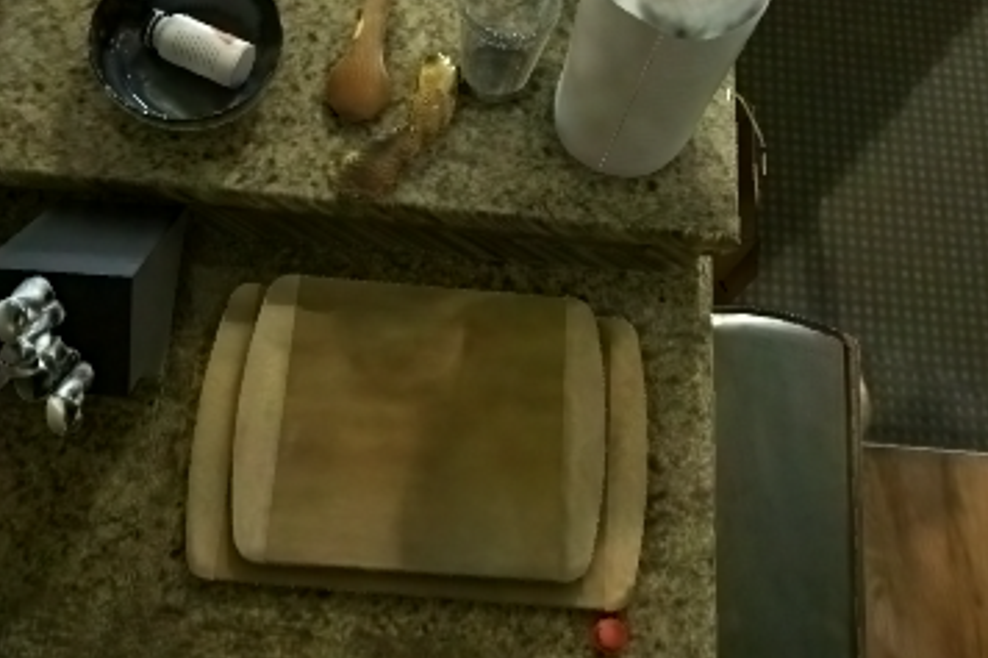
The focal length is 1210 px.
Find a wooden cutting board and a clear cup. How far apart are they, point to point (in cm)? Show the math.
Wooden cutting board: pixel (353, 442), depth ≈ 118.2 cm
Clear cup: pixel (492, 54), depth ≈ 114.8 cm
Offset across the image ≈ 39.9 cm
Depth offset = 118.2 - 114.8 = 3.4 cm
Total distance = √(offset across the image² + depth offset²) = √(39.9² + 3.4²) = 40.0 cm
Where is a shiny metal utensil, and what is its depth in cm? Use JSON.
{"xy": [70, 395], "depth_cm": 96.4}
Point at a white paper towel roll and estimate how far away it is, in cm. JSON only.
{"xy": [648, 62], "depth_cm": 103.2}
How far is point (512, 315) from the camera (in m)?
1.254
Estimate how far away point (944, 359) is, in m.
2.223
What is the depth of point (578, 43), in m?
1.101
